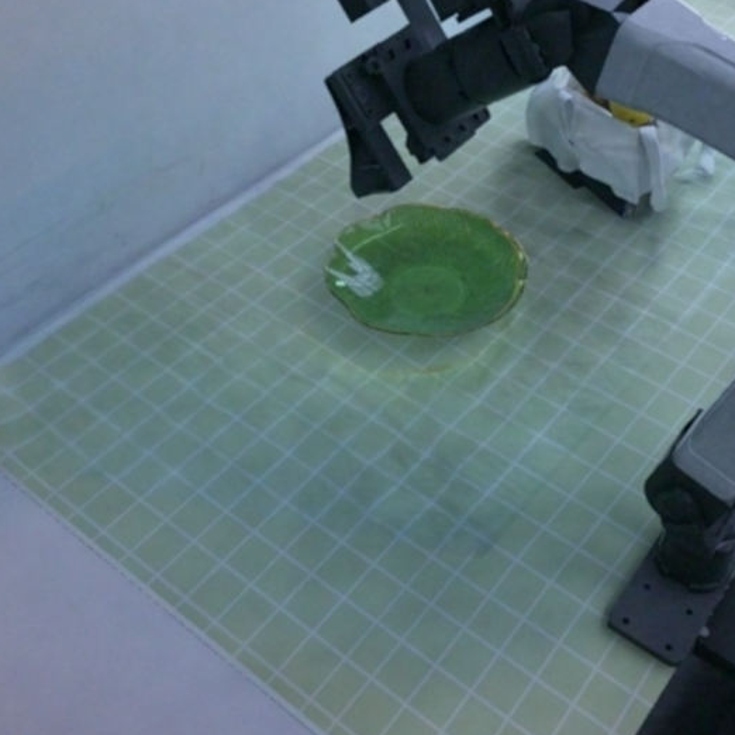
Estimate the distance from the camera to the green plate at (423, 240).
[A] 564.3 cm [B] 119.5 cm [C] 259.7 cm [D] 55.0 cm
Answer: [B] 119.5 cm
Checking: how far is the spot at pixel (4, 458) from my camera right now?
[A] 1013.7 cm [B] 99.3 cm [C] 467.3 cm [D] 215.4 cm
Answer: [B] 99.3 cm
Please determine whether the spot at pixel (83, 603) is closer to the camera than the spot at pixel (597, 69).
[A] No [B] Yes
Answer: [A] No
Not the pixel distance, the real one: how far is the green plate at (423, 240) from the spot at pixel (711, 228)?
[A] 37.2 cm [B] 81.0 cm
Answer: [A] 37.2 cm
How far is the spot at pixel (711, 228) from me, looking through this camera?
[A] 122.7 cm [B] 84.8 cm [C] 58.7 cm
Answer: [A] 122.7 cm
the spot at pixel (204, 732) or the spot at pixel (83, 266) nearer to camera
[A] the spot at pixel (83, 266) [B] the spot at pixel (204, 732)
Answer: [B] the spot at pixel (204, 732)
Depth to the spot at pixel (435, 572), please.
[A] 127.2 cm [B] 258.2 cm [C] 89.2 cm [D] 181.2 cm
Answer: [C] 89.2 cm
